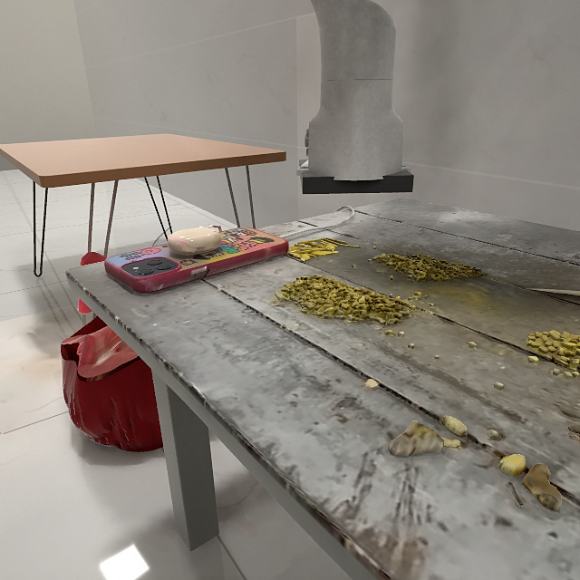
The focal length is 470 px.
Q: Is the brown food scrap seen at [538, 485] or the white earbud case seen at [178, 242] the nearer one?
A: the brown food scrap
Q: What would the white earbud case seen at [178, 242] measure tip to tip?
A: 1.9 inches
Q: Tell me the distance between the smartphone seen at [143, 263] and the white earbud case seen at [178, 242].
A: 1.3 inches
